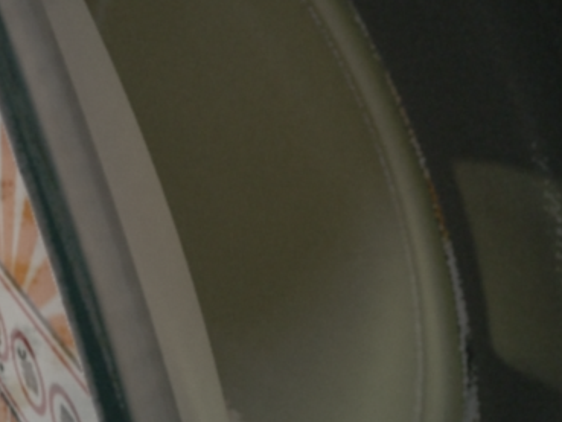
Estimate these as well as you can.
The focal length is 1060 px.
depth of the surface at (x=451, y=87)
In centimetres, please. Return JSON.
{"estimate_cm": 10.5}
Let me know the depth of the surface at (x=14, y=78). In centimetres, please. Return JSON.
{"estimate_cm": 6.1}
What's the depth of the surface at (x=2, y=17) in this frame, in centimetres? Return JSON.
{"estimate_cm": 6.1}
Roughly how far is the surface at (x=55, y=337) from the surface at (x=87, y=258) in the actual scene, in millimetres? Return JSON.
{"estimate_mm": 78}
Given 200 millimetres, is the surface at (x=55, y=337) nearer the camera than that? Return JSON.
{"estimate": true}
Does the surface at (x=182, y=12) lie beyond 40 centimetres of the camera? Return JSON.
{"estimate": false}
